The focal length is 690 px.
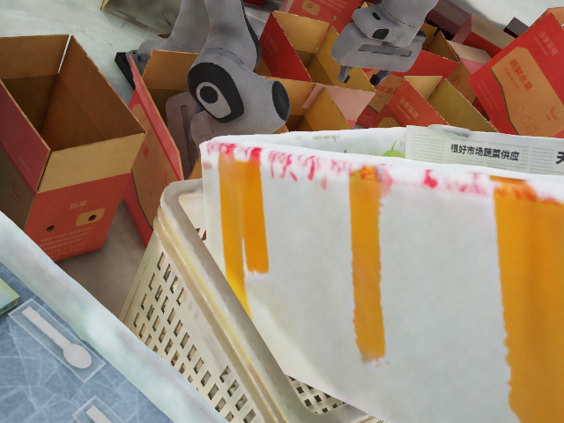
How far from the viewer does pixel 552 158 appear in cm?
99.7

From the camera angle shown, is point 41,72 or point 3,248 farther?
point 41,72

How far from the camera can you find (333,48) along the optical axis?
131.2 centimetres

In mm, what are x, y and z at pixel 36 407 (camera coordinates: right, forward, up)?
(-251, 704, -201)

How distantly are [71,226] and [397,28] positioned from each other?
681 millimetres

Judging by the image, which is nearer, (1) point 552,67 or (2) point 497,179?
(2) point 497,179

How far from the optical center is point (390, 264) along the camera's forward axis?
2.350ft

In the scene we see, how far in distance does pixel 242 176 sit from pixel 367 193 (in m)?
0.209

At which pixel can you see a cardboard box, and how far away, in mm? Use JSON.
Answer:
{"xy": [82, 123], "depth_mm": 1193}

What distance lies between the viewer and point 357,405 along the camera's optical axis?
787mm

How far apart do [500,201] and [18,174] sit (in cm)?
72.0

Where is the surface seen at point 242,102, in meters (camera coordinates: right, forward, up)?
(-0.065, 1.146, 0.181)

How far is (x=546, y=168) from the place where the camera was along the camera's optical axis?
39.52 inches

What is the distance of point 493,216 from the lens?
617 millimetres

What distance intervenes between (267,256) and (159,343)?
260 millimetres

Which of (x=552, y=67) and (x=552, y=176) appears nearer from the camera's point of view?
(x=552, y=176)

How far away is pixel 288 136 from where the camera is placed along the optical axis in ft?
3.372

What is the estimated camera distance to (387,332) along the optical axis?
73.5 cm
